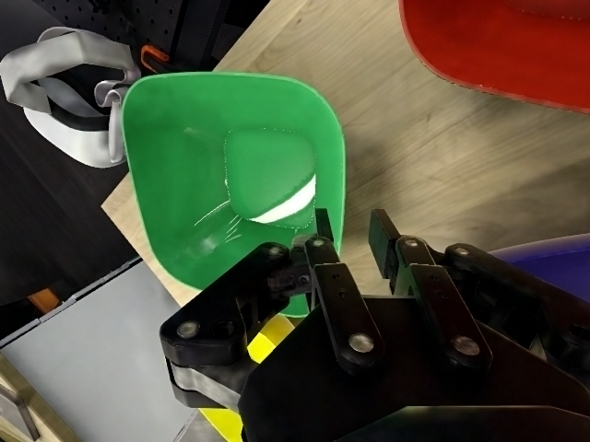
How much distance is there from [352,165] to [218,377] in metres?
0.23

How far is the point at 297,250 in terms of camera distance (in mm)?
131

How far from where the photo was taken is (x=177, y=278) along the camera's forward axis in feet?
1.00

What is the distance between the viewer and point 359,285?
0.32 meters

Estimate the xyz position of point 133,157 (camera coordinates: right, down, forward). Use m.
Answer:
(-0.144, -0.056, 0.265)

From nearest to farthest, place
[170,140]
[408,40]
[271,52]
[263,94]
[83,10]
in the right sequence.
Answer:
[408,40] < [263,94] < [271,52] < [170,140] < [83,10]

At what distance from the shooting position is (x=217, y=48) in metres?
1.19

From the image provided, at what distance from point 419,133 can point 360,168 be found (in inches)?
2.19

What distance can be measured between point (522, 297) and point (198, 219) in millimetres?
294

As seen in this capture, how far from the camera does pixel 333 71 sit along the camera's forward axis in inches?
9.78

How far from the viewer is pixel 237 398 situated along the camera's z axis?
0.247ft

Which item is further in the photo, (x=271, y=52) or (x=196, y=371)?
(x=271, y=52)

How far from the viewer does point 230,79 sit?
210 millimetres

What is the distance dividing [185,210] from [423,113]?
0.24m

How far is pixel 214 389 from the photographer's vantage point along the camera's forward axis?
0.08 metres

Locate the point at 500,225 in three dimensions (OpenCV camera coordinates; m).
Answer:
(0.169, 0.003, 0.246)

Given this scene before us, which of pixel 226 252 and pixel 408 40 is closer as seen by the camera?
pixel 408 40
